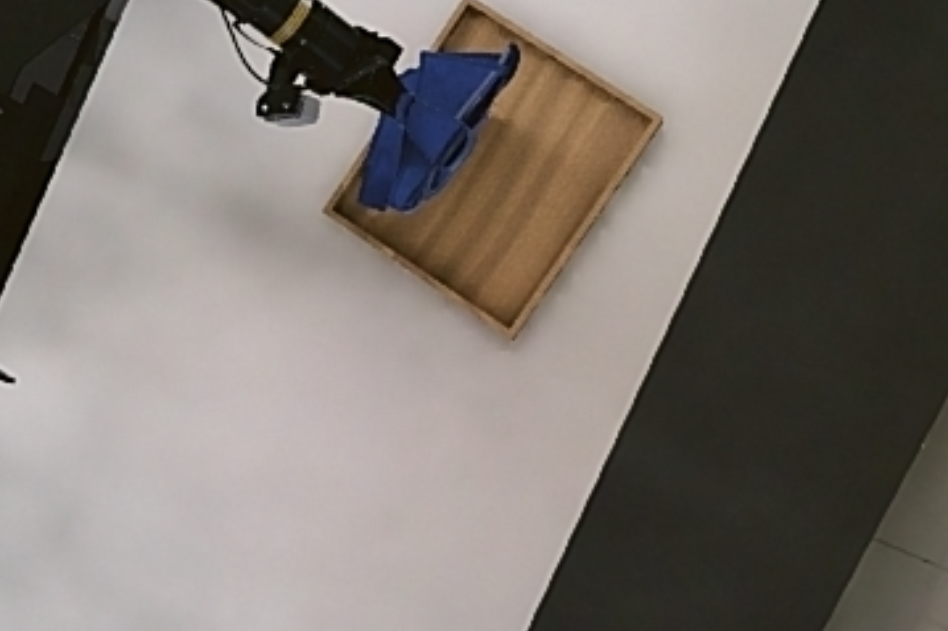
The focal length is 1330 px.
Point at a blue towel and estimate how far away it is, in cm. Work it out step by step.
Pixel: (444, 93)
Edges: (399, 102), (474, 144)
Apparent span = √((474 - 399)² + (144 - 102)²) = 86 px
Real span ≈ 8.6 cm
Depth = focal length · real span / apparent span = 1330 · 8.6 / 86 = 133.0 cm
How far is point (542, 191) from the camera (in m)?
1.473
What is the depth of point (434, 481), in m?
1.497
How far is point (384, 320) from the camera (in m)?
1.510
